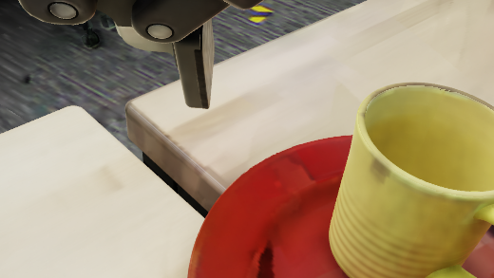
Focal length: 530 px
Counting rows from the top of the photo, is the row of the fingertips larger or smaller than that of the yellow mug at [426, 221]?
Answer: smaller
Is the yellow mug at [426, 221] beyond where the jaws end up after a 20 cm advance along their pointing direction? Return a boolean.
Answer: false
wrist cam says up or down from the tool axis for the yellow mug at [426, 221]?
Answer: down
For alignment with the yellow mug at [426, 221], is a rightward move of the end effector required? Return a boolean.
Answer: true
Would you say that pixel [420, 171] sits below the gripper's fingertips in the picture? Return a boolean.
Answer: true
